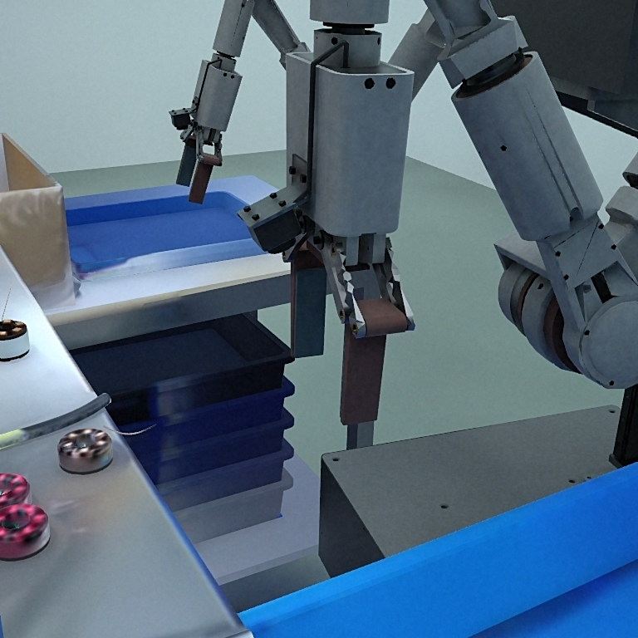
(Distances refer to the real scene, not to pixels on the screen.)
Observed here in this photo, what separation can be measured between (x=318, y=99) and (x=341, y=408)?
168 mm

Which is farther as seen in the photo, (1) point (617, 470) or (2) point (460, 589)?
(1) point (617, 470)

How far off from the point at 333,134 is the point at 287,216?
0.056 meters

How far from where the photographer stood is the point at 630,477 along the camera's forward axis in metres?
0.687

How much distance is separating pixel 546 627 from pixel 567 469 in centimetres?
76.0

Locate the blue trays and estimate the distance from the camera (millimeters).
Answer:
[178, 458], 1504 millimeters

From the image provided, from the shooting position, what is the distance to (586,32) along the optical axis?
87.2 centimetres

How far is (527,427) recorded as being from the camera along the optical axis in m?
1.489

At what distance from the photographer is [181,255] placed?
134.0 cm

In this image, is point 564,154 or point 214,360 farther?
point 214,360

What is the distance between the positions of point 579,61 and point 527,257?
382mm

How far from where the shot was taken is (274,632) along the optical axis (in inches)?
21.24

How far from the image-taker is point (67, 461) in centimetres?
57.4

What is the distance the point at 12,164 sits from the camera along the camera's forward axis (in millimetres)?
1385

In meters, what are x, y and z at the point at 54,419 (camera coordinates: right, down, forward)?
(-0.189, 0.072, 0.624)

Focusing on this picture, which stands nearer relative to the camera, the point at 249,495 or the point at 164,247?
the point at 164,247

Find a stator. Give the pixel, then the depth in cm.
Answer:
(72, 449), 57.7 cm

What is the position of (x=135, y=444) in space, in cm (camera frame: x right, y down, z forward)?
(-30.5, 20.8, 145.3)

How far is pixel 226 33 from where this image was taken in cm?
120.1
